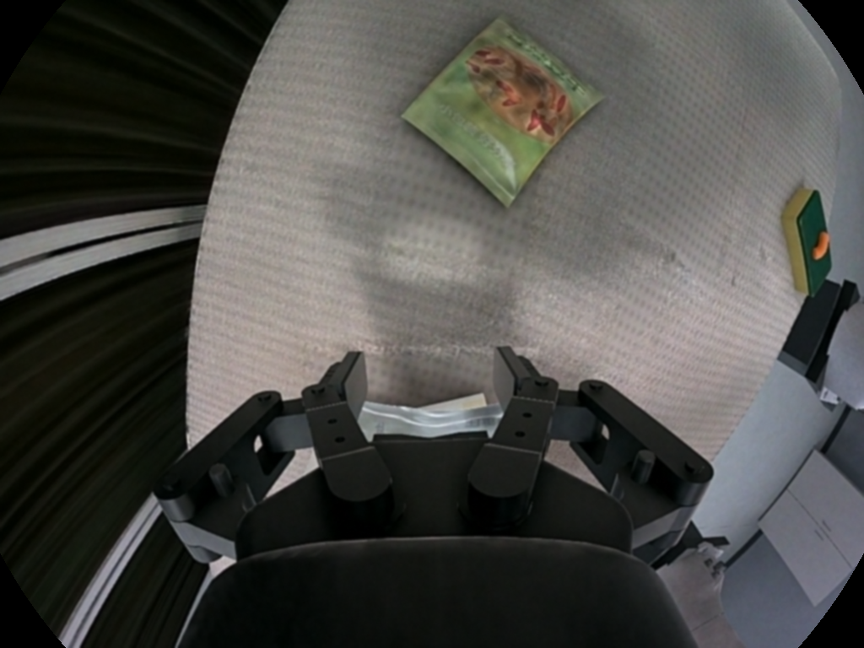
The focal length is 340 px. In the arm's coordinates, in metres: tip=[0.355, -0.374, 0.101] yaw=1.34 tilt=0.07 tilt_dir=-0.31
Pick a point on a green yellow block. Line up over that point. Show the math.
Green yellow block: pixel (811, 280)
Spot straight below the gripper: (429, 311)
Error right in the image ~ 0.417 m
Error up in the image ~ 0.037 m
Image right, in the arm's axes = (cos(yaw), sin(yaw)) = (cos(1.34), sin(1.34)) = (0.229, 0.973)
Image up, in the arm's axes = (-sin(yaw), cos(yaw)) = (-0.973, 0.229)
Move = error right * image right + error up * image up = 0.417 * (0.229, 0.973) + 0.037 * (-0.973, 0.229) = (0.059, 0.414) m
Target = tip + move = (0.355, -0.374) + (0.059, 0.414) = (0.414, 0.040) m
Length of the move = sqrt(0.059**2 + 0.414**2) = 0.418 m
Lined up already (within 0.02 m)? 0.418 >= 0.02, so no
